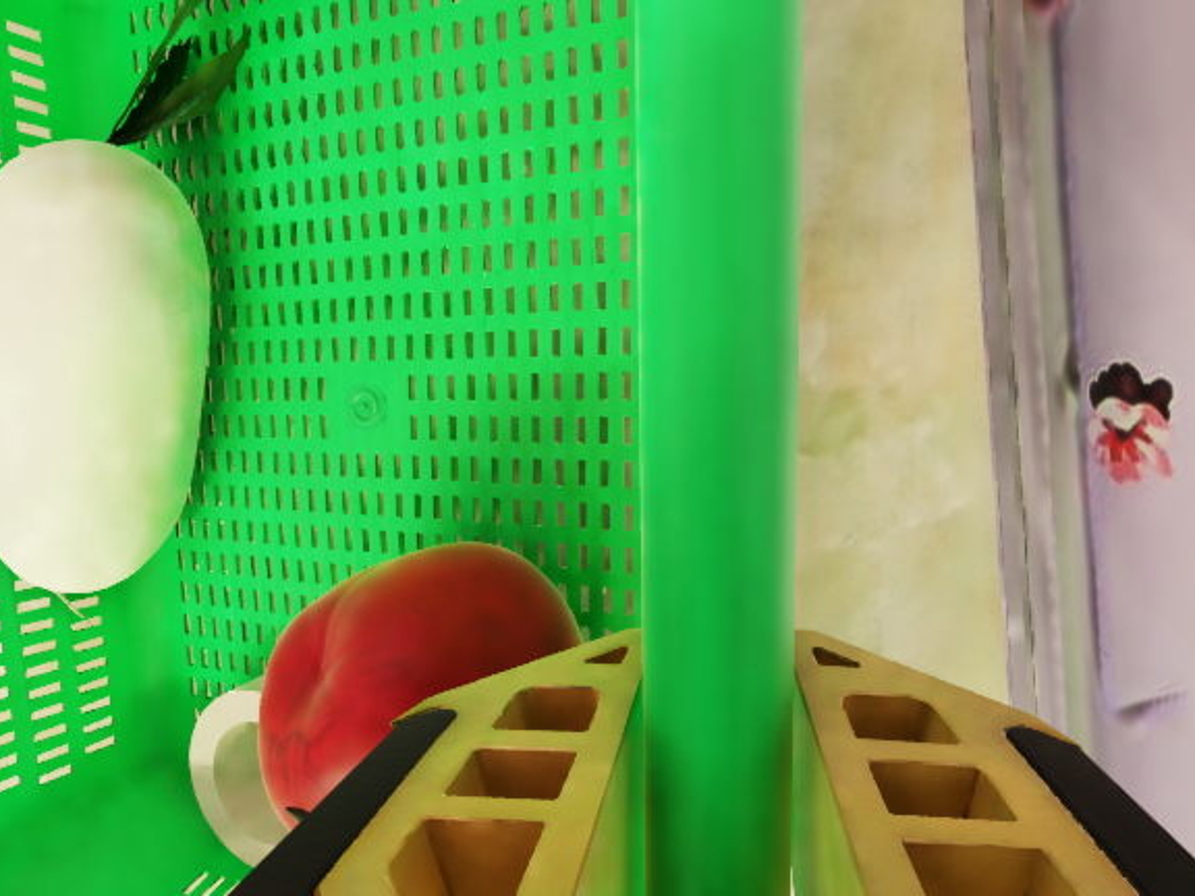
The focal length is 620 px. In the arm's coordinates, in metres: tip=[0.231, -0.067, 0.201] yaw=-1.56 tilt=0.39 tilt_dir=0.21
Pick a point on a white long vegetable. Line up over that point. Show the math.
White long vegetable: at (84, 376)
Spot straight below the gripper: (744, 519)
Offset right in the picture: about -0.170 m
Offset up in the picture: about 0.048 m
Picture right, in the arm's axes = (cos(yaw), sin(yaw)) = (cos(-1.56), sin(-1.56)) = (0.011, -1.000)
Picture up, in the arm's axes = (-sin(yaw), cos(yaw)) = (1.000, 0.011)
Move = offset right * picture right + offset up * picture up = -0.170 * (0.011, -1.000) + 0.048 * (1.000, 0.011) = (0.046, 0.171) m
Target = tip + move = (0.231, -0.067) + (0.046, 0.171) = (0.277, 0.104) m
Distance to move = sqrt(0.046^2 + 0.171^2) = 0.177 m
Lined up to begin with (within 0.02 m)? 0.177 >= 0.02, so no
